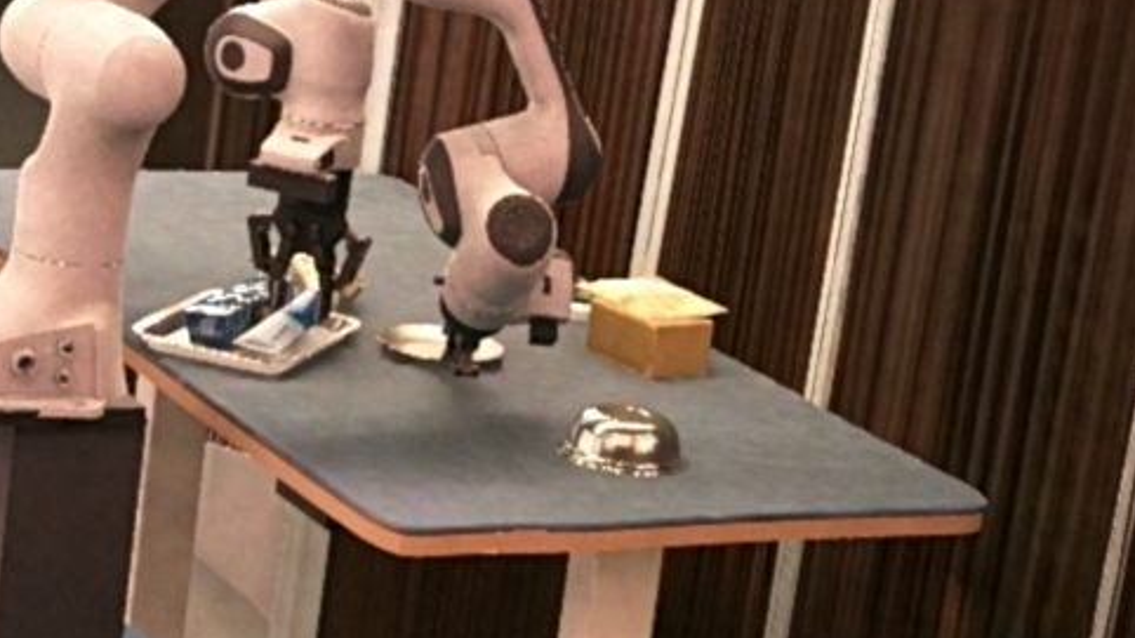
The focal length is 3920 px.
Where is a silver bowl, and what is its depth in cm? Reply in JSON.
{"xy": [644, 432], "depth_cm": 383.9}
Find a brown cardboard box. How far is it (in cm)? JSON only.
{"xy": [648, 359], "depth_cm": 419.1}
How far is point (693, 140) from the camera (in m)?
4.599
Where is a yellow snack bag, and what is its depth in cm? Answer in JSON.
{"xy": [658, 300], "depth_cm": 424.0}
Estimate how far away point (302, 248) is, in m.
4.108
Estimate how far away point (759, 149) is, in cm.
443.2
